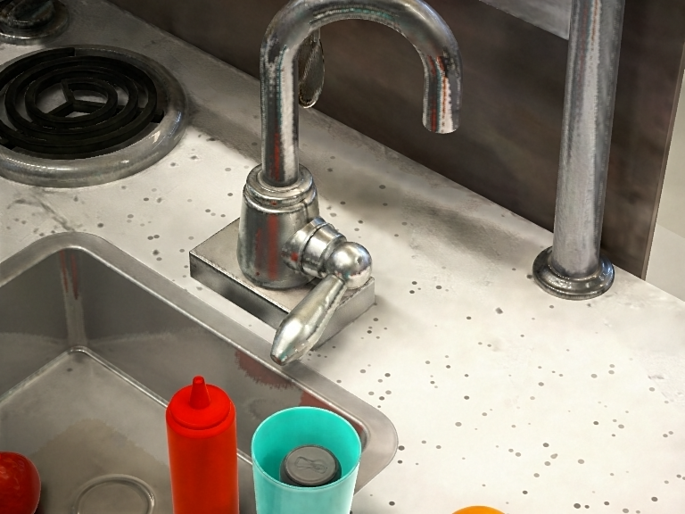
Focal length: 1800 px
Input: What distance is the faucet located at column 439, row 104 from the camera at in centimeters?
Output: It's 86.3 cm away.
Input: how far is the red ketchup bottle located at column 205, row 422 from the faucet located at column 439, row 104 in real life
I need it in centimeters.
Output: My estimate is 18.9 cm.
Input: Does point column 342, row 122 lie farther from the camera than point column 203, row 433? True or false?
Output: true
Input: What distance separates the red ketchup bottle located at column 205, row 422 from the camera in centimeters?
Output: Roughly 85.7 cm from the viewpoint.
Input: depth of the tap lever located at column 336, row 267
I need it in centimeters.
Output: Close to 90.6 cm.
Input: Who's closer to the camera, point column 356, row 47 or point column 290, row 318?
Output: Point column 290, row 318, I think.
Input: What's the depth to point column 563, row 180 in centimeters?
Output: I'd estimate 92.5 cm.
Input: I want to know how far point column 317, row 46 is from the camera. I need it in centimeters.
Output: I'd estimate 97.5 cm.
